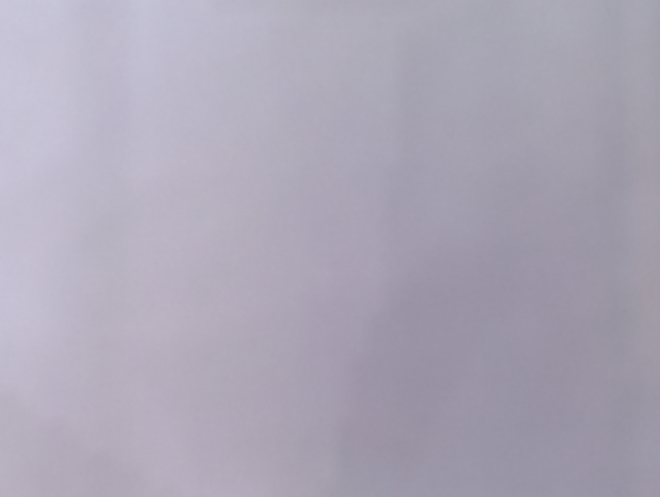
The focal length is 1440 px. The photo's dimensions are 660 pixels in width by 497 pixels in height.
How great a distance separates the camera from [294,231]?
3.43 inches

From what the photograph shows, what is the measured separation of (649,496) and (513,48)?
0.092ft

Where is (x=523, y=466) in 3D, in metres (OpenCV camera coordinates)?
(0.011, 0.013, 0.086)

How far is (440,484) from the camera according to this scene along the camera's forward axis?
3.37 inches

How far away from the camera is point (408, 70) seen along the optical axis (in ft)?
0.288

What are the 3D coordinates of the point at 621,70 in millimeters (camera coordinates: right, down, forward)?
(18, -11, 88)

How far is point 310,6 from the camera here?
0.290ft

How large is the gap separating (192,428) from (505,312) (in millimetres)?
20

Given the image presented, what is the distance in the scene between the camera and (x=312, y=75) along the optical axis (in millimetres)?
88

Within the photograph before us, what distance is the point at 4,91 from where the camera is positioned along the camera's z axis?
0.088m

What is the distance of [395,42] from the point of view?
88 millimetres

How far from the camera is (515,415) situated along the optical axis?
0.086 metres

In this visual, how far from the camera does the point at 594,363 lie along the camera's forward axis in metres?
0.086

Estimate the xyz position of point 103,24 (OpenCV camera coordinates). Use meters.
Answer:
(-0.014, -0.014, 0.088)

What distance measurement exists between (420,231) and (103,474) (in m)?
0.024

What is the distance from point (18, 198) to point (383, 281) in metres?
0.023
